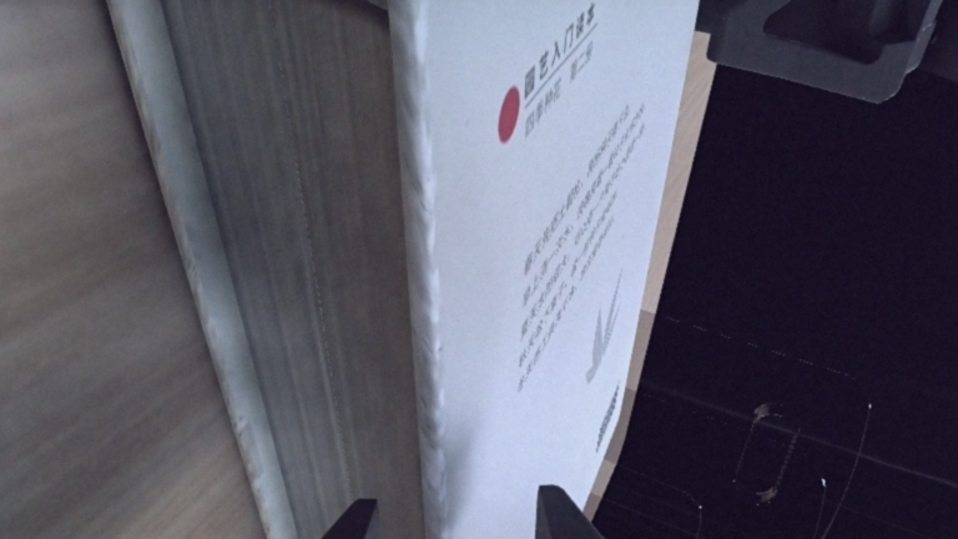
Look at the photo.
how far is pixel (247,361) off the gripper centerline, left or right (cm)? Use a full sentence. Taken left-right from the claw, pixel (247,361) is located 3.2cm left.
how far is pixel (175,508) off the gripper centerline, left or right (cm)? Use a full sentence. Taken left-right from the claw, pixel (175,508) is located 4.3cm left.
how far is pixel (273,424) off the gripper centerline, left or right (cm)? Use a full sentence. Taken left-right from the claw, pixel (273,424) is located 3.0cm left.
In the gripper's own coordinates, how far up or down is pixel (247,361) from its approach axis (cm)? Use a full sentence. On the wrist cam picture, pixel (247,361) is away from where the fingers aim, vertically, by 1.7cm up.
